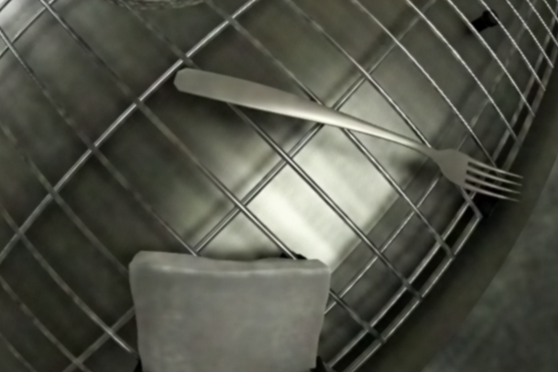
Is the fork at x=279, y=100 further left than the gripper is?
no

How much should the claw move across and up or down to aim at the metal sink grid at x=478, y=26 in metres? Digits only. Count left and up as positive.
-0.158, +0.175

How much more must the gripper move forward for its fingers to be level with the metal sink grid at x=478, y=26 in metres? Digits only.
0.041

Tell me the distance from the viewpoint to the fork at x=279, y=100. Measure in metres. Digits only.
0.126

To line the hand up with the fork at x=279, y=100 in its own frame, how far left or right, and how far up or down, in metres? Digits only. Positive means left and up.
-0.019, +0.112

